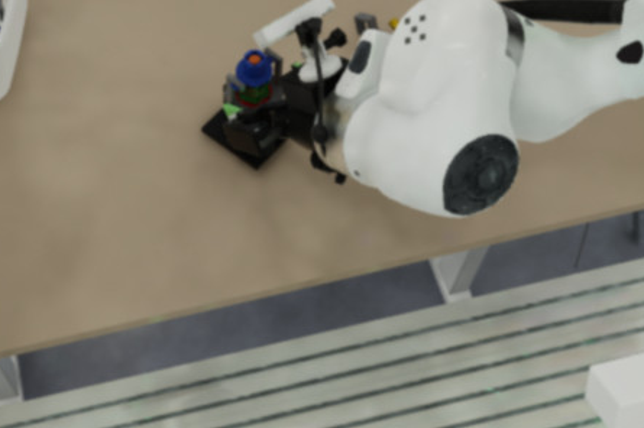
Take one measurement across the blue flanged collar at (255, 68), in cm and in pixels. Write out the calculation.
Actual size ≈ 3.7 cm
Endpoints: (245, 85), (264, 55)
Apparent size = √((264 − 245)² + (85 − 55)²) = 36 px
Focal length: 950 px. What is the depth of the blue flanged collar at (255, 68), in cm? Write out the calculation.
Depth = focal length × actual size ÷ apparent size = 950 × 3.7 ÷ 36 = 97.6 cm
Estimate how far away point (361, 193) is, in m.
1.05
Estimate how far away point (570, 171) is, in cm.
105.8
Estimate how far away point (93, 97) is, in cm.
113.1
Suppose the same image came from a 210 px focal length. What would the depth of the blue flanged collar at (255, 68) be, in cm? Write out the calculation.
Depth = focal length × actual size ÷ apparent size = 210 × 3.7 ÷ 36 = 21.6 cm
